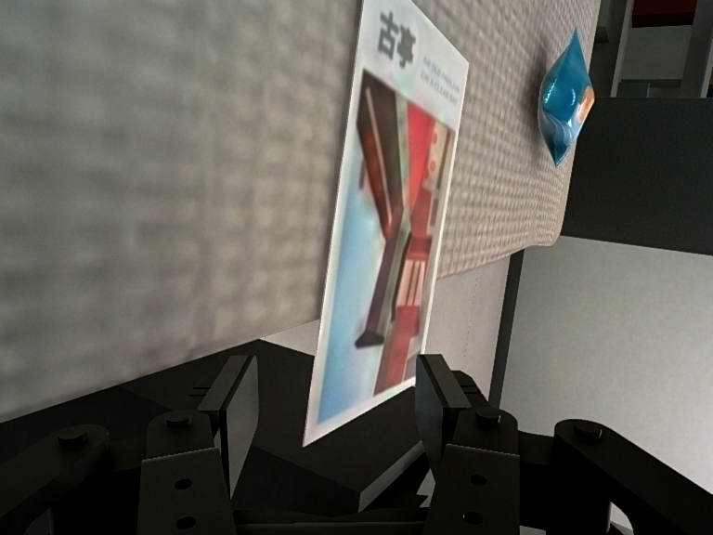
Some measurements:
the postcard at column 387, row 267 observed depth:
184 millimetres
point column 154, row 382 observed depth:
296 millimetres
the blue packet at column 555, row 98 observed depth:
312 millimetres
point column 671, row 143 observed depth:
1338 millimetres
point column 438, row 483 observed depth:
76 millimetres
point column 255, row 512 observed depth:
80 millimetres
